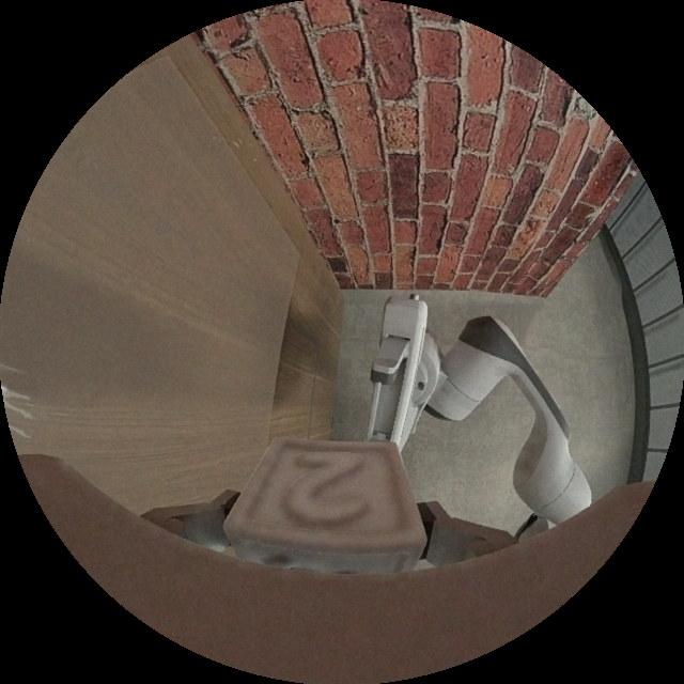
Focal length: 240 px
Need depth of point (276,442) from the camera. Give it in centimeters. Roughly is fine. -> Point (276,442) is at a depth of 9 centimeters.
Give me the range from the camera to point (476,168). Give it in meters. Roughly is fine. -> Along the camera's viewing axis, point (476,168) is 0.31 meters out.
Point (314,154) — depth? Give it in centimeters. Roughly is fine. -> The distance between the lens and point (314,154) is 34 centimeters.
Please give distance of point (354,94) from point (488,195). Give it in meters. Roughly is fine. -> Measured in 3D, the distance from point (354,94) to point (488,195) is 0.34 meters.
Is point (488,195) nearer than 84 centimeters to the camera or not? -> Yes
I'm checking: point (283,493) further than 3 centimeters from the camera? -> Yes
